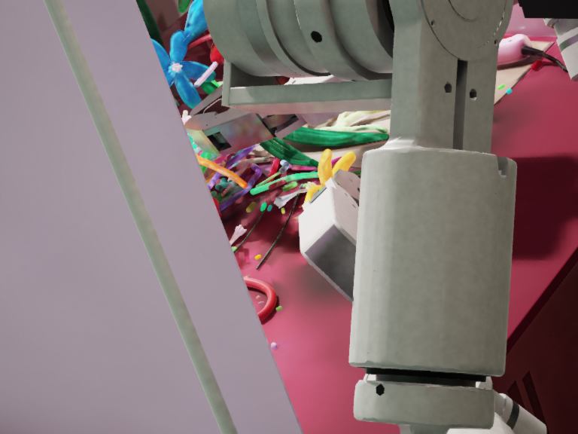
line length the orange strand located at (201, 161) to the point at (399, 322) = 3.1ft.
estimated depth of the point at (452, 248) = 4.1ft.
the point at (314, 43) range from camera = 4.3ft.
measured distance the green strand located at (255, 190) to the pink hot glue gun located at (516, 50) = 1.1ft.
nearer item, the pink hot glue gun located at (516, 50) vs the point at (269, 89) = The point at (269, 89).
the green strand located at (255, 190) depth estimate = 7.5ft.
